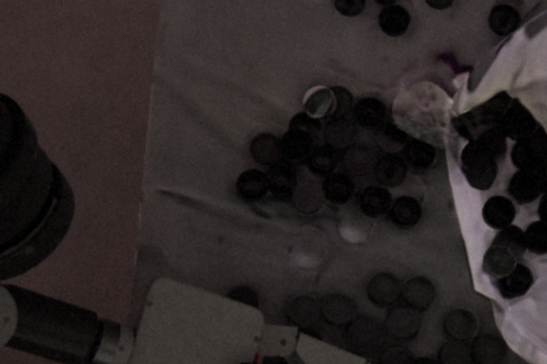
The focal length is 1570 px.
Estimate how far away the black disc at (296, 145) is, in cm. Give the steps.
Real span ≈ 3.5 cm
Opposite edges: (279, 145), (313, 145)
Apparent span = 313 - 279 = 34 px
Distance from the camera = focal length * real span / apparent span = 1570 * 3.5 / 34 = 161.6 cm
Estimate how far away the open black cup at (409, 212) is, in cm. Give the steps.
Real span ≈ 3.4 cm
Opposite edges: (388, 212), (421, 212)
Apparent span = 421 - 388 = 33 px
Distance from the camera = focal length * real span / apparent span = 1570 * 3.4 / 33 = 161.8 cm
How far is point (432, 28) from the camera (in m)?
1.663
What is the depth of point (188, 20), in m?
1.661
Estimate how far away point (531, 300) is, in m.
1.582
